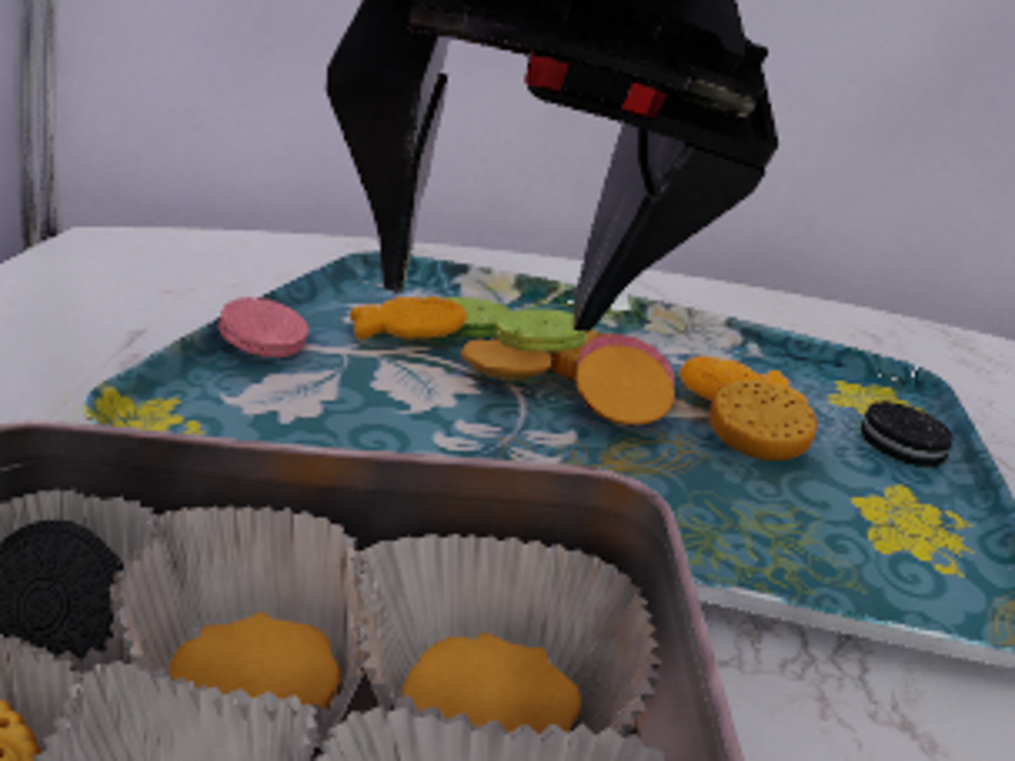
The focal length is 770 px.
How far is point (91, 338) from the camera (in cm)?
34.2
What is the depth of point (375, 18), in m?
0.155
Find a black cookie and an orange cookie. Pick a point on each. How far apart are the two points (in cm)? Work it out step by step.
Black cookie: at (929, 445), depth ~ 33.5 cm
Orange cookie: at (626, 392), depth ~ 32.5 cm
Difference in the image plane ~ 14.5 cm
Depth difference = 33.5 - 32.5 = 1.0 cm
Straight-line distance = sqrt(difference in the image plane**2 + depth difference**2) = sqrt(14.5**2 + 1.0**2) = 14.5 cm
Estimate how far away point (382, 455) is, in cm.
17.5
